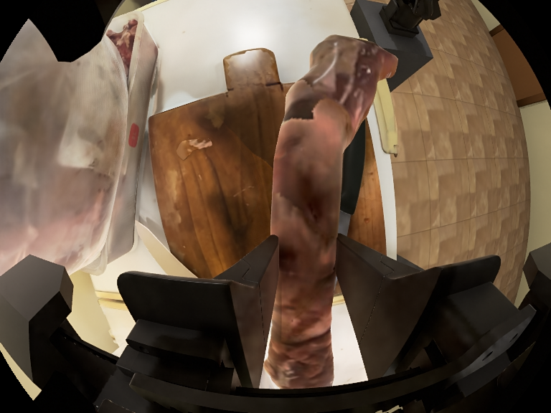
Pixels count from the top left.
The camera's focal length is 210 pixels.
nearest to cam (the long red meat strip located at [303, 362]|the small scrap located at [184, 150]): The long red meat strip.
depth at the spot at pixel [186, 200]: 27 centimeters.
camera range to the spot at pixel [300, 315]: 10 centimeters.
the white handled large knife located at [162, 257] camera distance: 27 centimeters.
